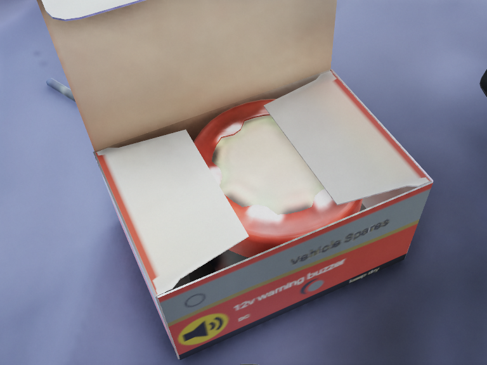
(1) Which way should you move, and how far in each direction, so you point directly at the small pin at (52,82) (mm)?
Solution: 86 mm left / 24 mm up
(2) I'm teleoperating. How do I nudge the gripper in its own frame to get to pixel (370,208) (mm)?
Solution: 31 mm right / 14 mm up / 51 mm forward
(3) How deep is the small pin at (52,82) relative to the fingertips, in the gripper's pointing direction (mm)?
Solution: about 155 mm
